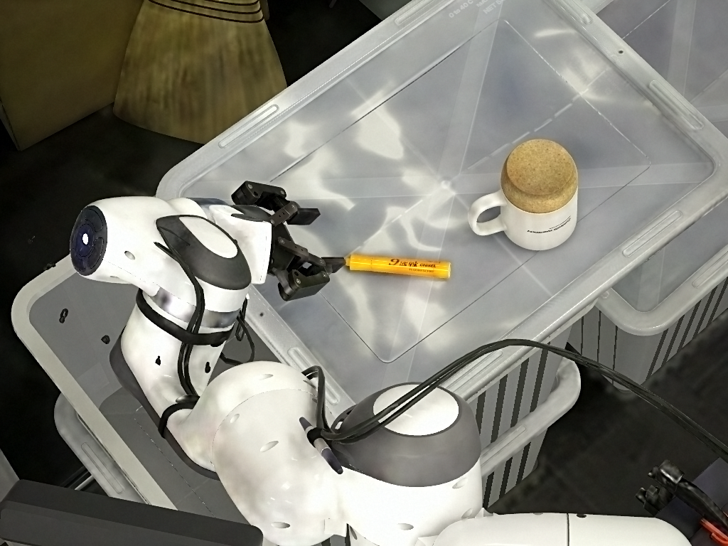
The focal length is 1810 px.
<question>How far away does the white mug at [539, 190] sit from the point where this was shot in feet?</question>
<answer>6.5</answer>
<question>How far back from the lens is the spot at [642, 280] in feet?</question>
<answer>7.9</answer>
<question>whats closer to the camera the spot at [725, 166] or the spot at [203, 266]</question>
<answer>spot at [203, 266]</answer>
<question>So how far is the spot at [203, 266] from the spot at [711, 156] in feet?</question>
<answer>2.3</answer>
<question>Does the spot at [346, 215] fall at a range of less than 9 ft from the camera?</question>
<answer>yes</answer>
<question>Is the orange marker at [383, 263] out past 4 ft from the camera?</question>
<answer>yes</answer>
